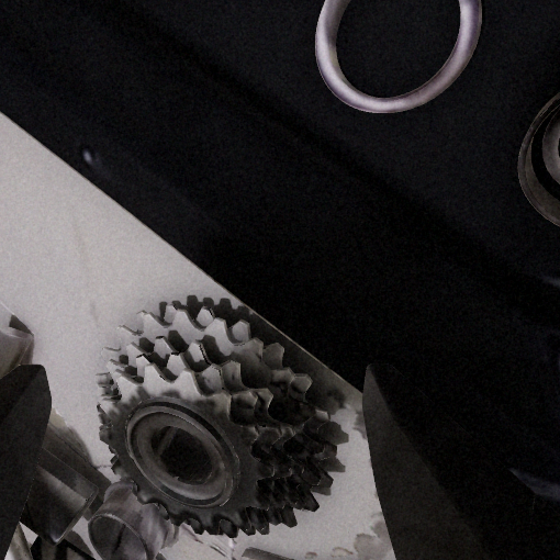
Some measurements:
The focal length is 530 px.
<question>Find out if the spot at [158, 192] is farther than 300 millimeters from the camera
Write 1 for yes and 0 for no.</question>
<answer>0</answer>
<question>I need to know which of the grey freewheel cassette at pixel [219, 424] and the metal bearing cup at pixel [545, 205] is farther from the camera.</question>
<answer>grey freewheel cassette</answer>
<question>Give the depth of the spot at [182, 540] relative to the camera. Report lengths in millimeters. Number only.</question>
<answer>241</answer>
<question>What's the difference between how far the spot at [52, 247] is and how far the spot at [210, 44] is from the camera, in millimeters? Number only.</question>
<answer>61</answer>
<question>What's the front-to-back distance from the metal ring at pixel [325, 52] to the spot at [248, 109], relative to the camera, in millimeters? Number only.</question>
<answer>21</answer>
